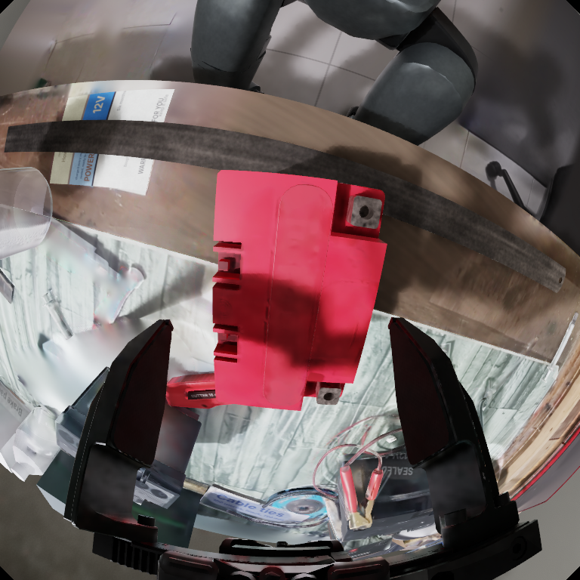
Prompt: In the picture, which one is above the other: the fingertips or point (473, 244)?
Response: point (473, 244)

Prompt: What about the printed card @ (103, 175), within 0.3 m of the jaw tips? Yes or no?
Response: yes

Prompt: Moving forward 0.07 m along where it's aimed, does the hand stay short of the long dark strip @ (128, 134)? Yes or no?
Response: yes

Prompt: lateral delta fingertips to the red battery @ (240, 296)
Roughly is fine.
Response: left: 0.02 m

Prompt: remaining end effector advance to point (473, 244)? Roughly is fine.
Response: 0.10 m

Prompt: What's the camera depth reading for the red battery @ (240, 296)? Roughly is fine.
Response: 0.11 m

